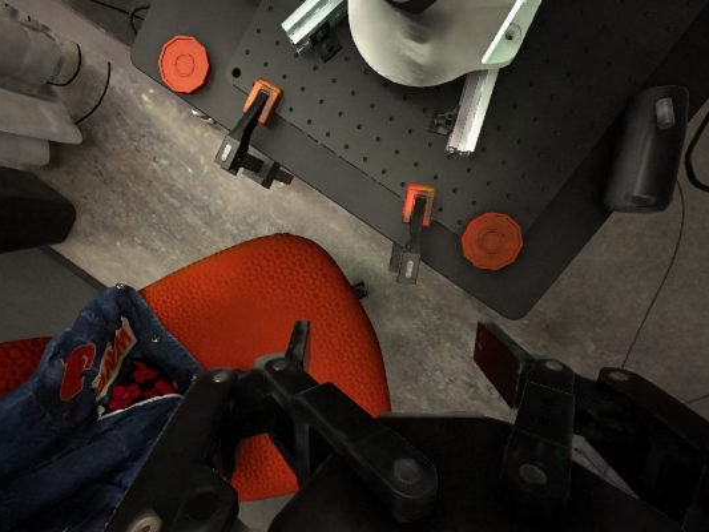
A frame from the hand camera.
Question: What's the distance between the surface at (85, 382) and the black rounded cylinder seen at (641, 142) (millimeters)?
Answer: 743 millimeters

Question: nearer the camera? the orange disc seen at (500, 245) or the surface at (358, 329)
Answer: The orange disc seen at (500, 245)

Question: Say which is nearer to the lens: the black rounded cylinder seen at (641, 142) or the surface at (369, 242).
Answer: The black rounded cylinder seen at (641, 142)

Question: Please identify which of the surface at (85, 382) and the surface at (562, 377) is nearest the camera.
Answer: The surface at (562, 377)

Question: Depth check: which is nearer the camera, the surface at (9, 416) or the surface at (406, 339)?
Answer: The surface at (9, 416)

